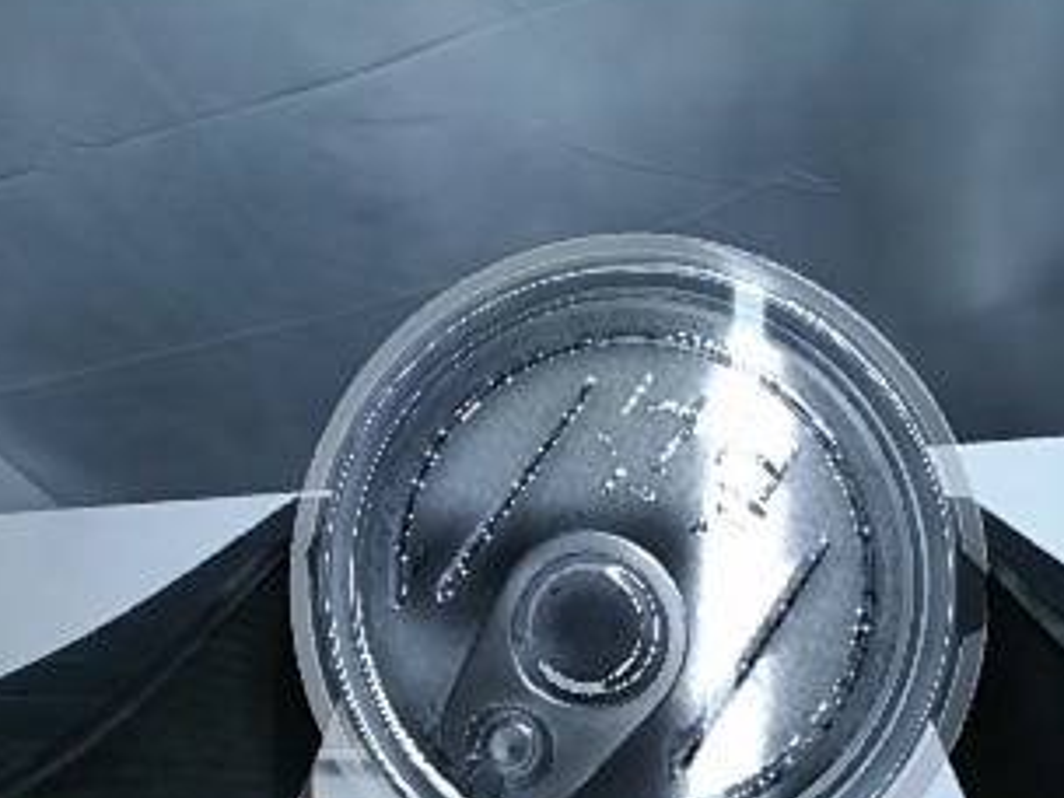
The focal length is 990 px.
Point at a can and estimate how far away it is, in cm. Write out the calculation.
Pixel: (670, 460)
Opposite edges: (291, 588), (986, 588)
Size in the image = 986 - 291 = 695 px
Actual size ≈ 7.1 cm
Depth = focal length · actual size / size in the image = 990 · 7.1 / 695 = 10.1 cm
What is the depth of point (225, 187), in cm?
95.9
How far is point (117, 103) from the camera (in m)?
0.908
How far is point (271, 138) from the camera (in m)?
0.906
